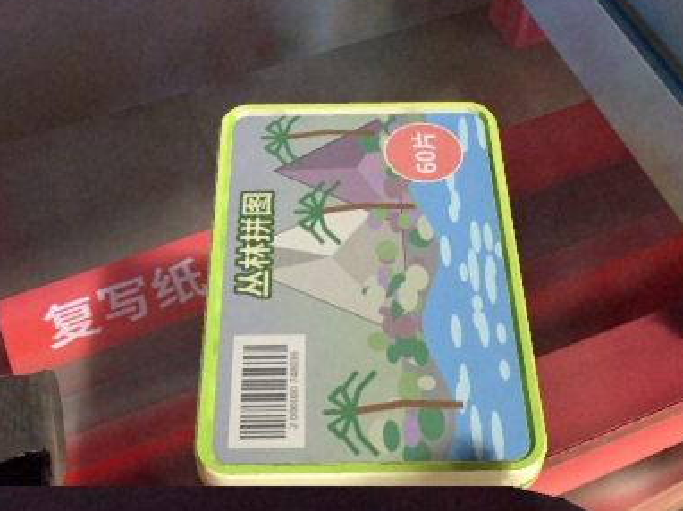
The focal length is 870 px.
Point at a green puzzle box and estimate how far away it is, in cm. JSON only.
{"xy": [371, 270], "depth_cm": 18.1}
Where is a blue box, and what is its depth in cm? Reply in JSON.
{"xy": [649, 143], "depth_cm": 21.5}
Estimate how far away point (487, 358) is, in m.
0.170
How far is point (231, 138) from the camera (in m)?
0.202
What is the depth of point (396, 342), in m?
0.172
